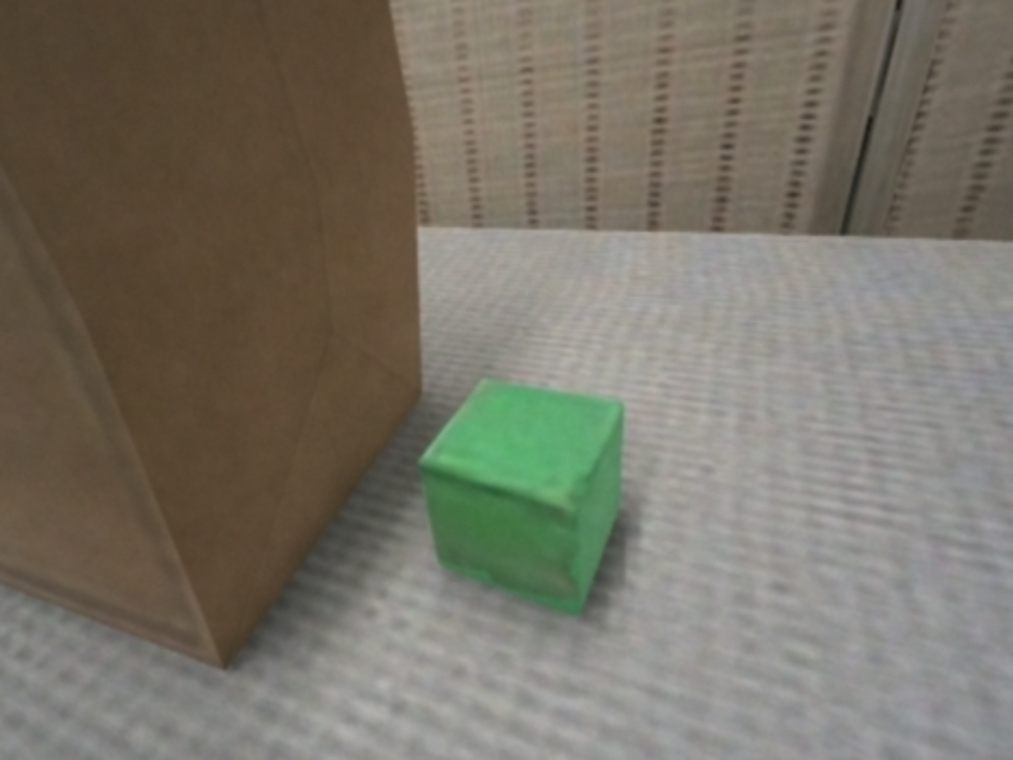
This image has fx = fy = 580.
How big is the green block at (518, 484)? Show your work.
Physical size ≈ 7.2 cm
Endpoints: (483, 582), (554, 389)
Apparent size = √((554 − 483)² + (582 − 389)²) = 206 px
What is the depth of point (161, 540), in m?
0.157
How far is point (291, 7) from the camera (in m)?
0.173
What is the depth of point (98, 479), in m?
0.153
